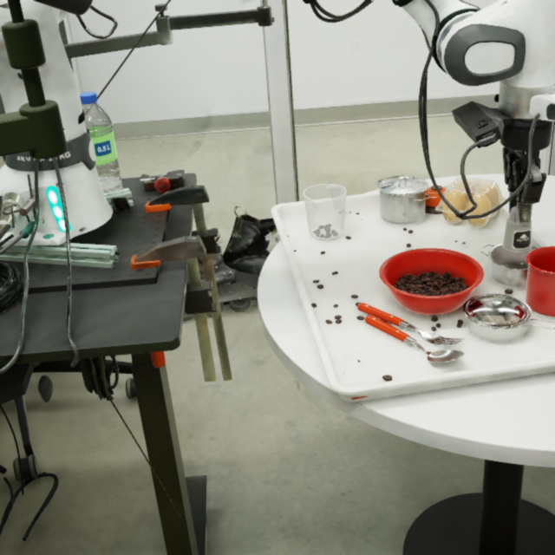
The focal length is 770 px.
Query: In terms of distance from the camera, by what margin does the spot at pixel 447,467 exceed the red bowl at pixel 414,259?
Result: 0.64 meters
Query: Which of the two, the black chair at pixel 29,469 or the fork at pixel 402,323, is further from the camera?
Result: the black chair
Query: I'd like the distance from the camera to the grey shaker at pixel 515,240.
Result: 1.25 meters
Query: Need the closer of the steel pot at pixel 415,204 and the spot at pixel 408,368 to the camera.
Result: the spot at pixel 408,368
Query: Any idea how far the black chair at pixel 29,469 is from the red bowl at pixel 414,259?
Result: 1.22 meters
